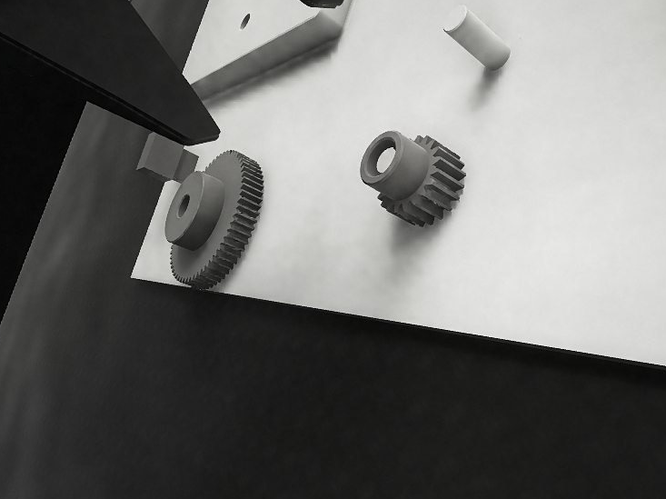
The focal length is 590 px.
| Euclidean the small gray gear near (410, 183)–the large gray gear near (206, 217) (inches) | 4.6 |
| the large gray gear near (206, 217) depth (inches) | 9.6 |
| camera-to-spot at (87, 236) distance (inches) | 19.0 |
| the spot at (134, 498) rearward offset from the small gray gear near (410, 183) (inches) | 4.0 |
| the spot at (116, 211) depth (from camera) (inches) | 17.3 |
